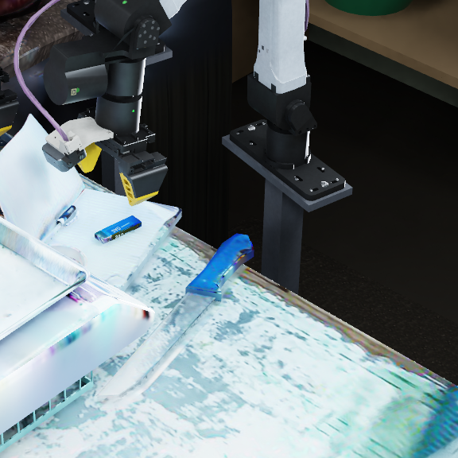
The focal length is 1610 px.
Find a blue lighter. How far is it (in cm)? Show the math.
Pixel: (114, 229)
Endpoints: (97, 239), (139, 219)
Size in pixels = √((139 − 97)² + (239 − 219)²) = 47 px
True size ≈ 6.6 cm
Depth = focal length × true size / size in pixels = 1610 × 6.6 / 47 = 226.1 cm
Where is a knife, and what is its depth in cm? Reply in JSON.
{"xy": [212, 275], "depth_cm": 213.3}
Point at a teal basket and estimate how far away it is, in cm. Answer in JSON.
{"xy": [32, 427], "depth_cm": 189.6}
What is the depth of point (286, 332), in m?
2.08
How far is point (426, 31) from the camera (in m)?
3.67
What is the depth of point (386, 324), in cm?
331.8
